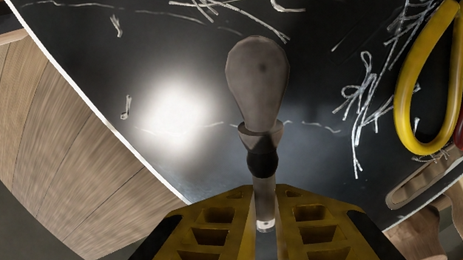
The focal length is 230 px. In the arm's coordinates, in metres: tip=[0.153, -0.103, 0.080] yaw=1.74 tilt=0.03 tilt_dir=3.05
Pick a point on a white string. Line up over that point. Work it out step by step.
White string: at (365, 114)
Where the gripper would land: (263, 132)
Error right in the picture ≈ 0.063 m
Error up in the picture ≈ 0.012 m
Picture right, in the arm's axes = (cos(yaw), sin(yaw)) = (cos(1.74), sin(1.74)) = (-0.168, 0.986)
Picture up, in the arm's axes = (-sin(yaw), cos(yaw)) = (-0.986, -0.168)
Move = error right * picture right + error up * picture up = 0.063 * (-0.168, 0.986) + 0.012 * (-0.986, -0.168) = (-0.022, 0.060) m
Goal = tip + move = (0.153, -0.103) + (-0.022, 0.060) = (0.131, -0.043) m
Distance to move = sqrt((-0.022)^2 + 0.060^2) = 0.064 m
Lined up to begin with (within 0.02 m)? 0.064 >= 0.02, so no
